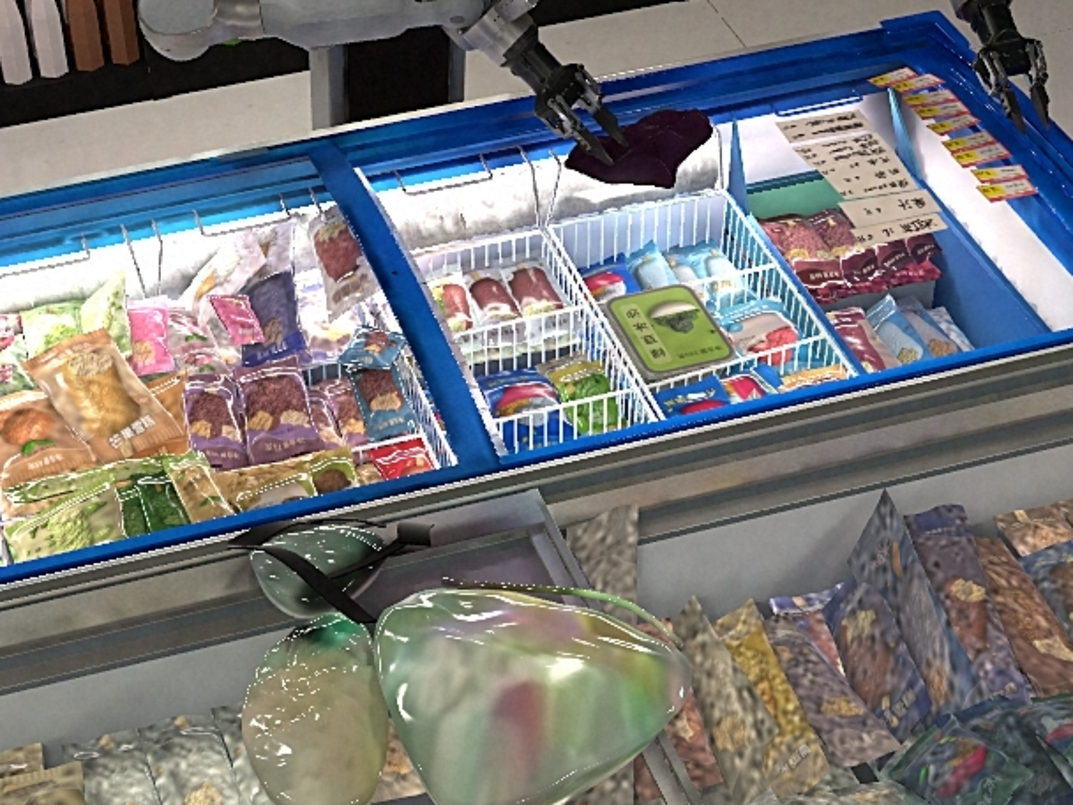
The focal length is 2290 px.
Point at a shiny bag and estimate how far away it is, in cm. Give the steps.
Position in the image: (517, 715)
Edge pixels: (255, 671), (691, 680)
Size in the image = sqrt((691 - 255)^2 + (680 - 671)^2) = 436 px
Physical size: about 43.4 cm
Distance from the camera = focal length * physical size / size in the image = 2290 * 43.4 / 436 = 227.9 cm
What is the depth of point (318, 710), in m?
2.230
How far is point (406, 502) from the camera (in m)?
2.529
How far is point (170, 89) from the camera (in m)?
4.728
